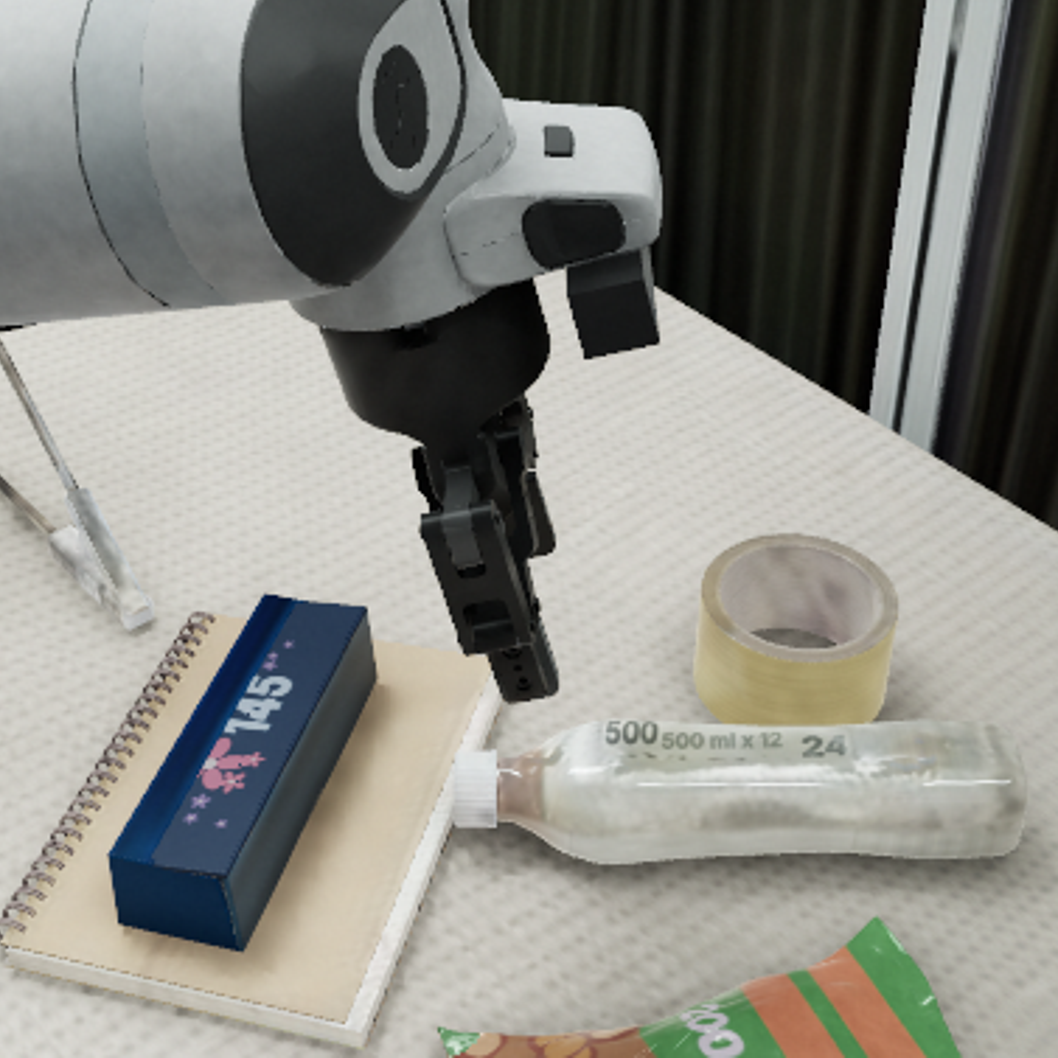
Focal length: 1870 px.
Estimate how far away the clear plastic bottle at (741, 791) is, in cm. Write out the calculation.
Physical span ≈ 21.5 cm
Endpoints: (497, 791), (1026, 791)
Apparent span = 1026 − 497 = 529 px
Distance from the camera = focal length × physical span / apparent span = 1870 × 21.5 / 529 = 76.0 cm
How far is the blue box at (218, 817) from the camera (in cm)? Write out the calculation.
Physical span ≈ 16.1 cm
Endpoints: (160, 934), (325, 603)
Apparent span = √((325 − 160)² + (934 − 603)²) = 370 px
Distance from the camera = focal length × physical span / apparent span = 1870 × 16.1 / 370 = 81.4 cm
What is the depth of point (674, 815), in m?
0.756
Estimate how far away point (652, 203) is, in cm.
58.9
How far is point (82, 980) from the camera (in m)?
0.717
